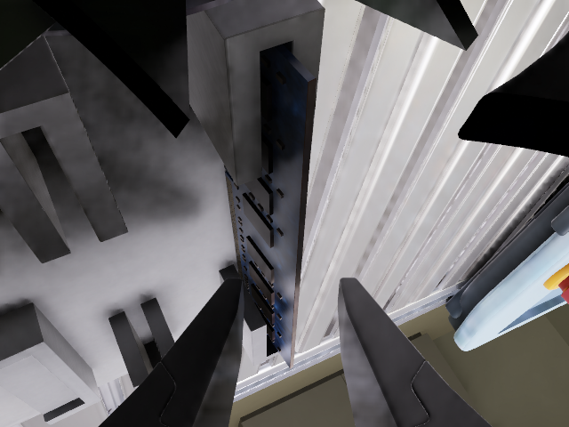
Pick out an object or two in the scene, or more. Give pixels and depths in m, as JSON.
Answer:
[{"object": "touchscreen control panel", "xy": [500, 304], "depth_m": 0.335}]

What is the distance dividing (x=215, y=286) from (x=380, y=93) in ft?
0.262

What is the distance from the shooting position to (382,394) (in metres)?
0.100

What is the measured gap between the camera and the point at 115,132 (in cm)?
11.2

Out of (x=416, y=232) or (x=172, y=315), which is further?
(x=416, y=232)

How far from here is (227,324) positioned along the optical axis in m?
0.120

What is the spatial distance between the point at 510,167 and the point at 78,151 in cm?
21.5

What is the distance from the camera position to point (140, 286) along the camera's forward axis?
165 mm

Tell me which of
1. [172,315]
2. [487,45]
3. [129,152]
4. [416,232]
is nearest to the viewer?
[129,152]

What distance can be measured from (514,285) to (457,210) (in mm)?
88

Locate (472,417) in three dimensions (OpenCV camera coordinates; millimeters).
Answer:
(31, 33, 93)

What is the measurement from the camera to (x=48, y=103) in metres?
0.070

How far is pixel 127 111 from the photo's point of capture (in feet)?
0.359

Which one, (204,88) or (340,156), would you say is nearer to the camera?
(204,88)

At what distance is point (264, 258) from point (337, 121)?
0.185 feet

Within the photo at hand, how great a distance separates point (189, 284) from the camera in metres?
0.177

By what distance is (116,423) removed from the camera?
0.092 metres

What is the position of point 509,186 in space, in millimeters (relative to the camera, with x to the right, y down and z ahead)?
(106, -13, 270)
